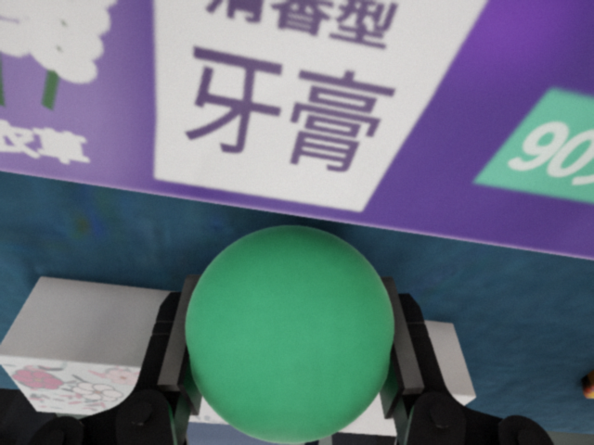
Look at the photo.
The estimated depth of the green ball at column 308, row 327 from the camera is 0.089 metres.
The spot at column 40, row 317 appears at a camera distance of 0.151 metres.
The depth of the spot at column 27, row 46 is 0.061 metres.
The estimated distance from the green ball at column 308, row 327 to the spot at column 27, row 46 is 0.075 metres.
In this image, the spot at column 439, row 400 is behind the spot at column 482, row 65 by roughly 0.030 metres.
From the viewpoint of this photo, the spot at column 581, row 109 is 0.069 metres away.
